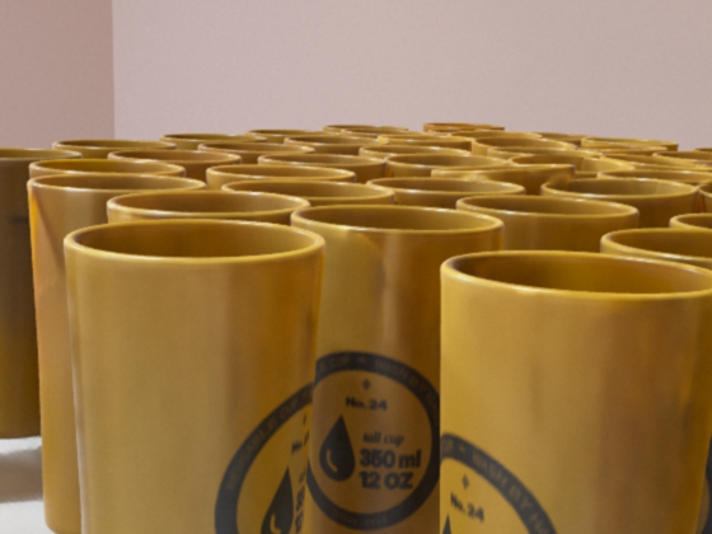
**Question:** Is the gold cup located at x=220, y=333 less than 11 cm from the camera? Return JSON.
**Answer:** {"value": false}

**Question:** Is the surface at x=62, y=364 less than 90 cm from the camera? Return JSON.
**Answer:** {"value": true}

**Question:** Is the surface at x=129, y=266 less than 10 cm from the camera? Return JSON.
**Answer:** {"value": false}

**Question:** Is the surface at x=246, y=525 less than 12 cm from the camera? Return JSON.
**Answer:** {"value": false}

**Question:** Is the surface at x=178, y=464 less than 17 cm from the camera? Return JSON.
**Answer:** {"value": false}

**Question:** Is the surface at x=294, y=417 less than 20 cm from the camera? Return JSON.
**Answer:** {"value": false}

**Question:** the depth at the surface at x=293, y=416? Report lengths in cm. No need to be exact. Return JSON.
**Answer:** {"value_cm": 29}

